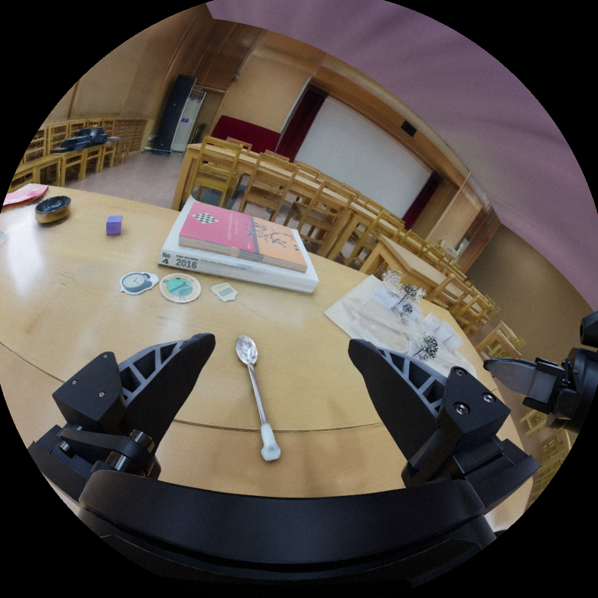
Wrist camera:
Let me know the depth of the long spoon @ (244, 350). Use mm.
254 millimeters

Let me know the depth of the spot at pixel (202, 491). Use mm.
11 millimeters

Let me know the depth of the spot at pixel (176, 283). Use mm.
276 millimeters

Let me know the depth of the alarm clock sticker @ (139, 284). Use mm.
241 millimeters

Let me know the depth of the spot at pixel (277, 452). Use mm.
169 millimeters

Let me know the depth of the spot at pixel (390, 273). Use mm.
555 millimeters

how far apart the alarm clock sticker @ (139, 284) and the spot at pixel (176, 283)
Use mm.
55 millimeters

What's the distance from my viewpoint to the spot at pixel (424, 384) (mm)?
66 millimeters

